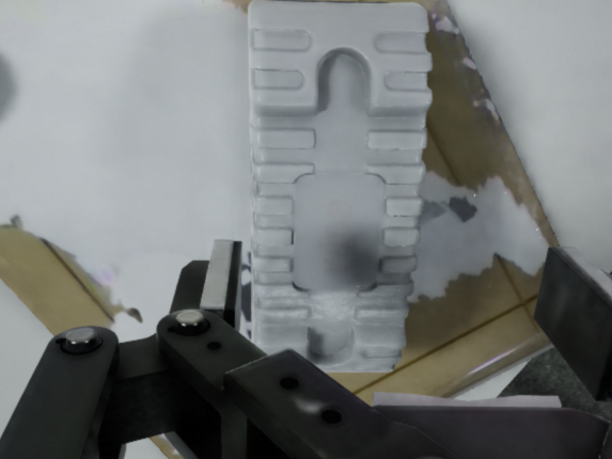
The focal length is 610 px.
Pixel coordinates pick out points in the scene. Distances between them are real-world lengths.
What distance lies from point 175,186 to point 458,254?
0.404 feet

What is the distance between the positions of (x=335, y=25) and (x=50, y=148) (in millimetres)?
121

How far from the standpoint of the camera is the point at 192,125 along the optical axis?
0.23 metres

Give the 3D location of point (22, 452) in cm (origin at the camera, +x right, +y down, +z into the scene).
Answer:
(-3.8, 3.0, 8.1)

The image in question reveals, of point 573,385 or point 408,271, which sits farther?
point 573,385

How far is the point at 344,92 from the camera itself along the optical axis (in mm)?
189

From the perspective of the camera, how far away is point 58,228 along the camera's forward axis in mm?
246

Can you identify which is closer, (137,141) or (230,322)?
(230,322)

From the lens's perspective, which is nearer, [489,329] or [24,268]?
[24,268]

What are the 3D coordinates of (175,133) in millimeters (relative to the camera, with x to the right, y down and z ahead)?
(-50, -37, 235)

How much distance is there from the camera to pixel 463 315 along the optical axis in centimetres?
27.4

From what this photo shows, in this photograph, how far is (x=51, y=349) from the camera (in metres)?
0.10

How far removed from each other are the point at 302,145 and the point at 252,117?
0.02 m

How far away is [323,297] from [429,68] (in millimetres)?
82

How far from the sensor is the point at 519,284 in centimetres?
27.0

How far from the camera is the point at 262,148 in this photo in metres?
0.19

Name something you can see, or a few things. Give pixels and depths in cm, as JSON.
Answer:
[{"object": "grey whiteboard eraser", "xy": [364, 113], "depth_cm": 19.0}]

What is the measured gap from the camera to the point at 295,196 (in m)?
0.19
